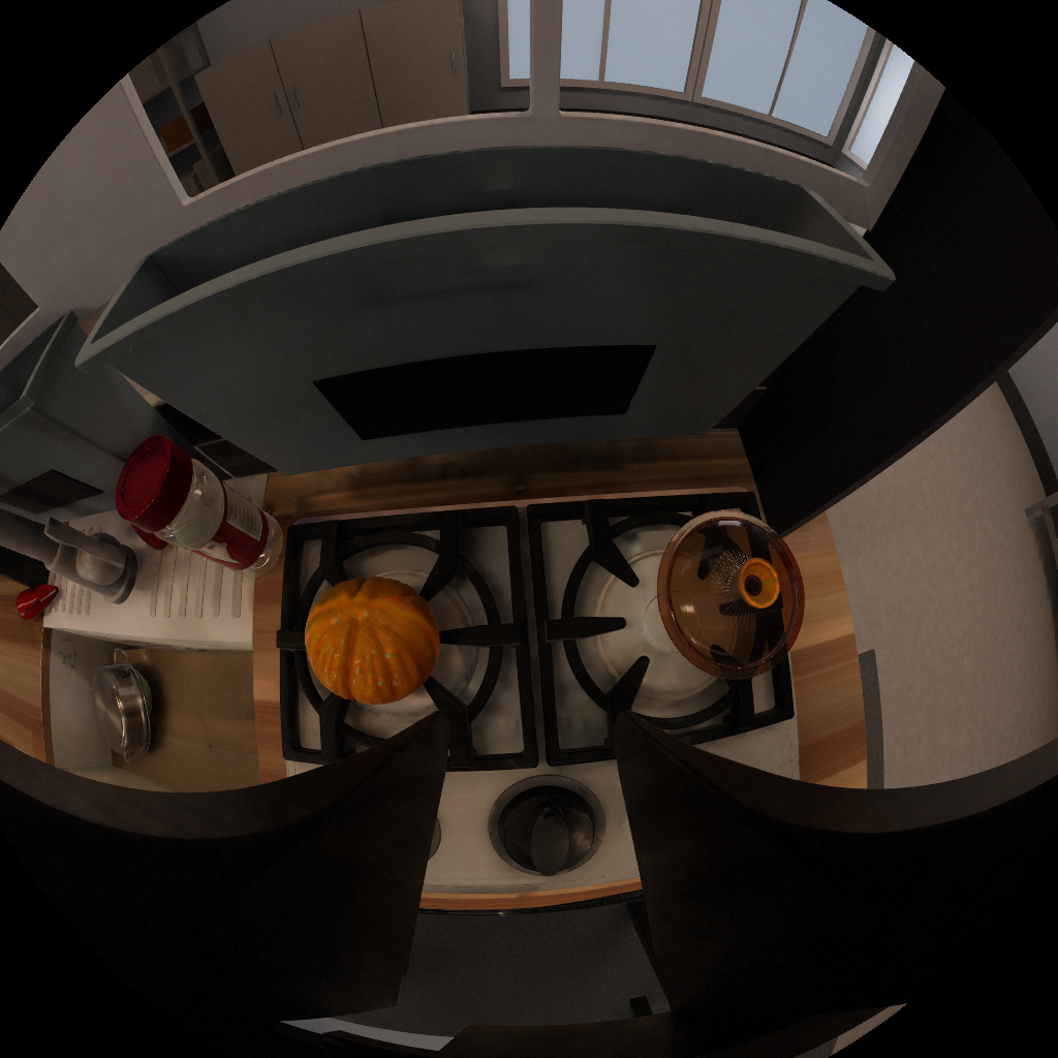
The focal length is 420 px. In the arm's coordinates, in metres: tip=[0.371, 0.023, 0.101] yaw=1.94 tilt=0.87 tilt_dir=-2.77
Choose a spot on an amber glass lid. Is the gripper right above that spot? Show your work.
Amber glass lid: at (748, 615)
Where the gripper would land: (531, 701)
Error right in the picture ≈ 0.101 m
Error up in the picture ≈ 0.034 m
Picture right, in the arm's axes = (cos(yaw), sin(yaw)) = (cos(1.94), sin(1.94)) = (-0.361, 0.933)
Picture up, in the arm's axes = (-sin(yaw), cos(yaw)) = (-0.933, -0.361)
Move = error right × picture right + error up × picture up = 0.101 × (-0.361, 0.933) + 0.034 × (-0.933, -0.361) = (-0.068, 0.082) m
New position = tip + move = (0.371, 0.023) + (-0.068, 0.082) = (0.303, 0.105) m
Distance to move = √((-0.068)² + 0.082²) = 0.107 m
Lined up (within 0.02 m)? 0.107 ≥ 0.02, so no
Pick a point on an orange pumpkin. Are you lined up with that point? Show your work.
Orange pumpkin: at (376, 665)
Where the gripper would land: (531, 701)
Error right in the picture ≈ -0.060 m
Error up in the picture ≈ 0.015 m
Picture right, in the arm's axes = (cos(yaw), sin(yaw)) = (cos(1.94), sin(1.94)) = (-0.361, 0.933)
Picture up, in the arm's axes = (-sin(yaw), cos(yaw)) = (-0.933, -0.361)
Move = error right × picture right + error up × picture up = -0.060 × (-0.361, 0.933) + 0.015 × (-0.933, -0.361) = (0.008, -0.061) m
New position = tip + move = (0.371, 0.023) + (0.008, -0.061) = (0.379, -0.038) m
Distance to move = √(0.008² + (-0.061)²) = 0.062 m
Lined up (within 0.02 m)? 0.062 ≥ 0.02, so no
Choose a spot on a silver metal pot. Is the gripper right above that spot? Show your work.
Silver metal pot: at (113, 701)
Where the gripper would land: (531, 701)
Error right in the picture ≈ -0.397 m
Error up in the picture ≈ -0.061 m
Picture right, in the arm's axes = (cos(yaw), sin(yaw)) = (cos(1.94), sin(1.94)) = (-0.361, 0.933)
Picture up, in the arm's axes = (-sin(yaw), cos(yaw)) = (-0.933, -0.361)
Move = error right × picture right + error up × picture up = -0.397 × (-0.361, 0.933) + (-0.061) × (-0.933, -0.361) = (0.200, -0.348) m
New position = tip + move = (0.371, 0.023) + (0.200, -0.348) = (0.571, -0.325) m
Distance to move = √(0.200² + (-0.348)²) = 0.401 m
Lined up (within 0.02 m)? 0.401 ≥ 0.02, so no
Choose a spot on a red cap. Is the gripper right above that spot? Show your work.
Red cap: at (155, 475)
Where the gripper would land: (531, 701)
Error right in the picture ≈ -0.168 m
Error up in the picture ≈ 0.082 m
Picture right, in the arm's axes = (cos(yaw), sin(yaw)) = (cos(1.94), sin(1.94)) = (-0.361, 0.933)
Picture up, in the arm's axes = (-sin(yaw), cos(yaw)) = (-0.933, -0.361)
Move = error right × picture right + error up × picture up = -0.168 × (-0.361, 0.933) + 0.082 × (-0.933, -0.361) = (-0.016, -0.186) m
New position = tip + move = (0.371, 0.023) + (-0.016, -0.186) = (0.355, -0.163) m
Distance to move = √((-0.016)² + (-0.186)²) = 0.187 m
Lined up (within 0.02 m)? 0.187 ≥ 0.02, so no
